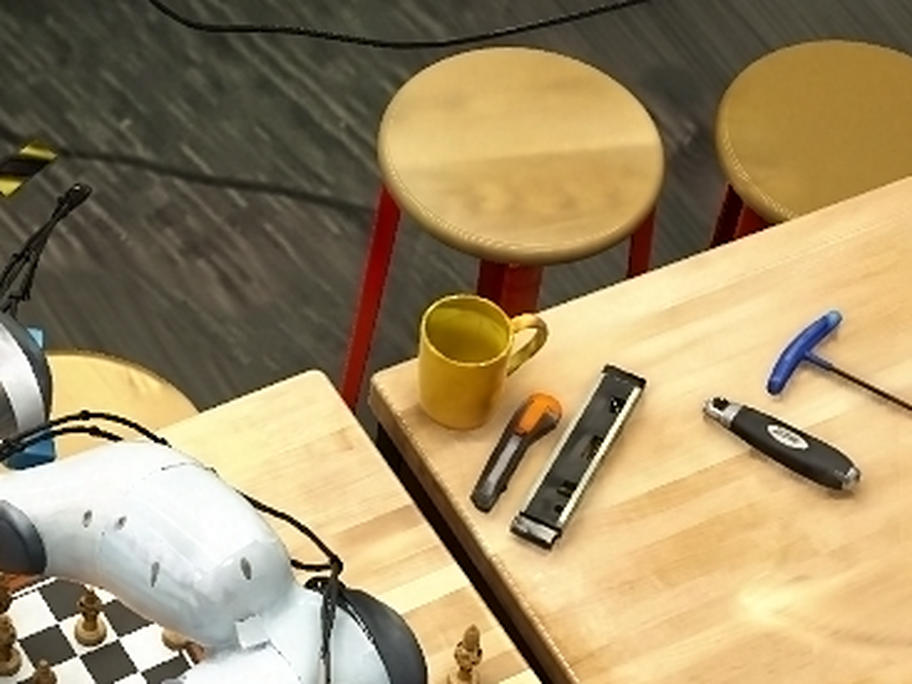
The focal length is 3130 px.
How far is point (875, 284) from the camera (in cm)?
311.4
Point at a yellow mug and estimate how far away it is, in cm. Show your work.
Location: (468, 376)
Opposite edges: (451, 429), (493, 303)
Apparent size = √((493 - 451)² + (429 - 303)²) = 133 px
Actual size ≈ 12.5 cm
Distance = focal length · actual size / apparent size = 3130 · 12.5 / 133 = 294.2 cm
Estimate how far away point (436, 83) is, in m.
3.677
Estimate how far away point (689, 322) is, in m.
3.060
